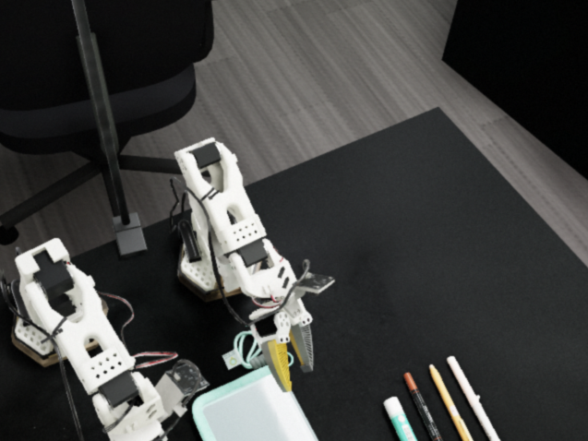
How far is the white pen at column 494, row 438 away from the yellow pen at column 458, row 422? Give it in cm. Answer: approximately 4.8 centimetres
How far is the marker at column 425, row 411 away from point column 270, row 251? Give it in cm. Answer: approximately 29.2 centimetres
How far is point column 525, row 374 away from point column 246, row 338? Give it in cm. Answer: approximately 38.2 centimetres
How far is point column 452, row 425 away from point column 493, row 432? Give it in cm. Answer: approximately 5.1 centimetres
